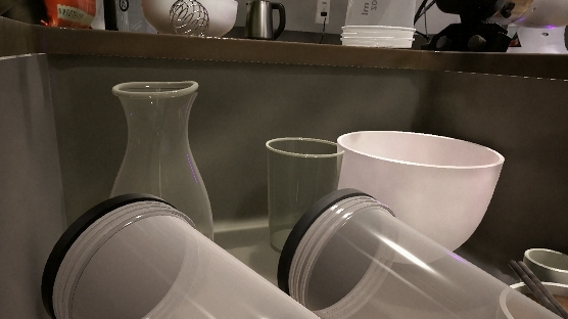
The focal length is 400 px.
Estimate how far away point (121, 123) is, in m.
0.36
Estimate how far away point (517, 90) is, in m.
0.36
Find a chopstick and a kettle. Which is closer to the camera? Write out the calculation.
Chopstick: at (521, 266), depth ≈ 29.7 cm
Kettle: at (265, 25), depth ≈ 170.1 cm
Comparison: 29.7 < 170.1
Closer to the camera: chopstick
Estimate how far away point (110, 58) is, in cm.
34.0
